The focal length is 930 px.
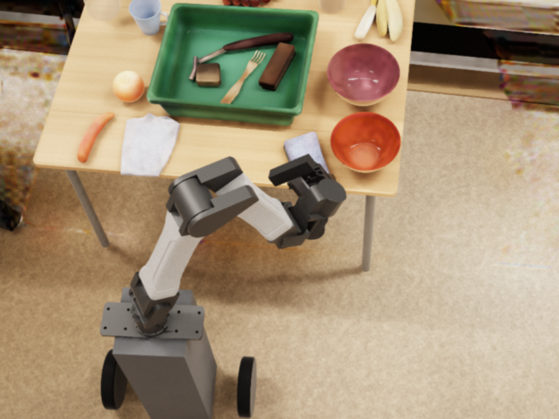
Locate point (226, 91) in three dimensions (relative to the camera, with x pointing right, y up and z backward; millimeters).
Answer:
(-118, 262, -2062)

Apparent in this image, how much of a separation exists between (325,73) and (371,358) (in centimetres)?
68.7

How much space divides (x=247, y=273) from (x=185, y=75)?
546 mm

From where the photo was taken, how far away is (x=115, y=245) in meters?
2.404

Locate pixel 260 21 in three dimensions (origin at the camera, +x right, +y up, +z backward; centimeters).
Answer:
(-4.3, 42.8, -211.5)

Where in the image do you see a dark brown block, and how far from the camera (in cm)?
[274, 64], 206.0 cm

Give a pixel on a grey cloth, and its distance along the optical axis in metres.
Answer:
[143,138], 2.005 metres

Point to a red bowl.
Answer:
(362,146)

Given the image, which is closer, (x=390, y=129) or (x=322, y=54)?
(x=390, y=129)

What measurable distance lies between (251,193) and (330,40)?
2.385 ft

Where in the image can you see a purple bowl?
(371, 84)

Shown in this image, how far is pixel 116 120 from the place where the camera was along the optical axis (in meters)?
2.045

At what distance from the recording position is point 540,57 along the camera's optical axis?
257.2 centimetres

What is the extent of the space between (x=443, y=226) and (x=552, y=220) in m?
0.278

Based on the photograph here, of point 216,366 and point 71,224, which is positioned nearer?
point 216,366

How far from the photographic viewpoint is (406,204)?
242.0cm

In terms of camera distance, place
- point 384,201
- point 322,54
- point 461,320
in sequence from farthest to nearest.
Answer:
point 384,201 > point 461,320 > point 322,54

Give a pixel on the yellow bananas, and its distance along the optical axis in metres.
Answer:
[395,25], 2.096 metres

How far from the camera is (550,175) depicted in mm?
2440

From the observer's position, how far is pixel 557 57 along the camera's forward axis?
256.1 centimetres

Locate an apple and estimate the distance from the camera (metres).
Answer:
(131, 85), 2.018 metres

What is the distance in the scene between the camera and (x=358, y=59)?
2047mm

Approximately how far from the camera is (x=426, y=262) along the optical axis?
2.337 m
